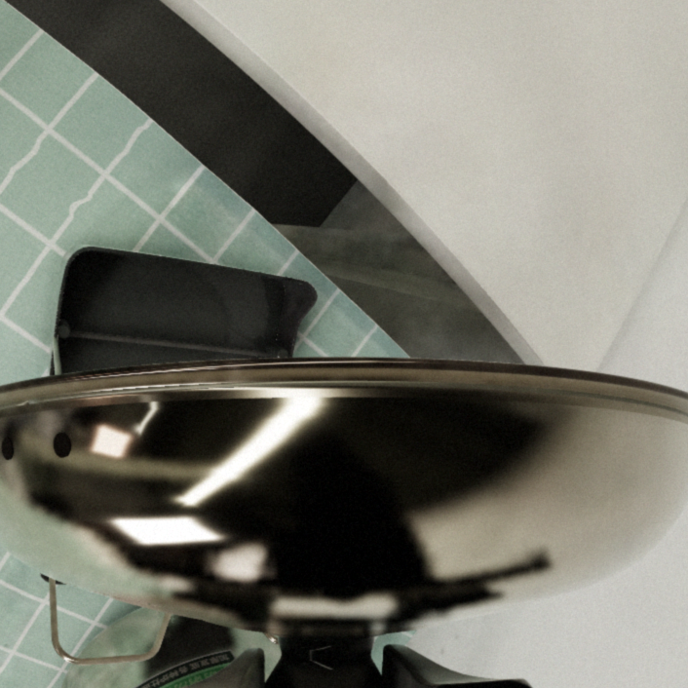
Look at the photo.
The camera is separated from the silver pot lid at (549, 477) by 8.0 centimetres.
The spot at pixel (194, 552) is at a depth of 7.9 centimetres.
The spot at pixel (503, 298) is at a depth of 47.1 centimetres.
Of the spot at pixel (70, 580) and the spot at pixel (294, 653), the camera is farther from the spot at pixel (294, 653).
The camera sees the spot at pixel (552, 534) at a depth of 8.3 centimetres.
